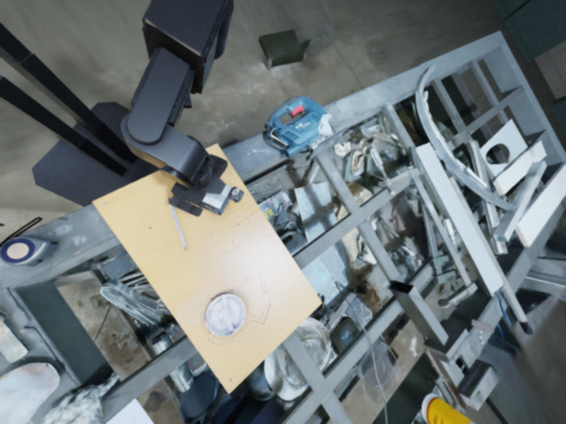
Q1. depth from camera for the grey rectangular tube at pixel (x=412, y=310)
Use a full sentence.
A1. The z-distance from the camera to the grey rectangular tube at pixel (x=412, y=310) is 66 cm.

Q2. Estimate depth: the spot at (x=328, y=301). Use a full sentence.
A2. In this image, the depth of the spot at (x=328, y=301) is roughly 92 cm.

Q3. From the viewpoint of this shot, is the grey tape measure at pixel (x=30, y=252) under 30 cm away? Reply YES or NO.
A3. NO

Q4. I'd like to know which is nearer the camera: the spot at (x=269, y=80) or the spot at (x=467, y=278). Use a full sentence.
A4. Comparing the spot at (x=269, y=80) with the spot at (x=467, y=278), the nearer to the camera is the spot at (x=467, y=278).

Q5. Roughly how far is the spot at (x=85, y=310) from the grey rectangular tube at pixel (x=412, y=310) in the actual scene? Use a full sentence.
A5. The segment joining the spot at (x=85, y=310) and the grey rectangular tube at pixel (x=412, y=310) has a length of 172 cm.

Q6. Let me check the distance from the grey tape measure at pixel (x=30, y=252) to the spot at (x=328, y=301). Use a full sentence.
A6. distance from the grey tape measure at pixel (x=30, y=252) to the spot at (x=328, y=301) is roughly 98 cm

Q7. Estimate depth: the spot at (x=482, y=177). Use a full sentence.
A7. Measured from the camera, the spot at (x=482, y=177) is 95 cm away.

Q8. How far off is the spot at (x=85, y=310) from whoever took this picture? Use a full sentence.
A8. The spot at (x=85, y=310) appears at a camera distance of 112 cm.

